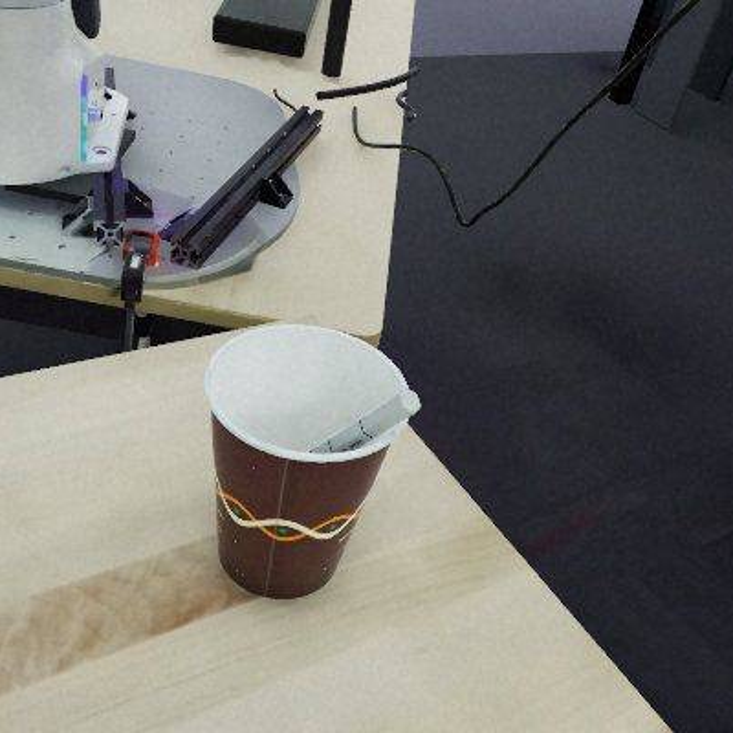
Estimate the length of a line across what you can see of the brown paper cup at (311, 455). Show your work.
True size ~ 12.4 cm
Endpoints: (300, 324), (323, 586)
Size in the image = sqrt((323 - 300)**2 + (586 - 324)**2) = 263 px
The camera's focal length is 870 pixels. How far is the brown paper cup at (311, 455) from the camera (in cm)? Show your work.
Depth = focal length * true size / size in the image = 870 * 12.4 / 263 = 41.0 cm
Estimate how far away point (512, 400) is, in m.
2.008
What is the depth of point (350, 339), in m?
0.401
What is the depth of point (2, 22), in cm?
66.2
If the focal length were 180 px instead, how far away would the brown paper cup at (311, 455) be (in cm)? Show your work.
Depth = focal length * true size / size in the image = 180 * 12.4 / 263 = 8.5 cm
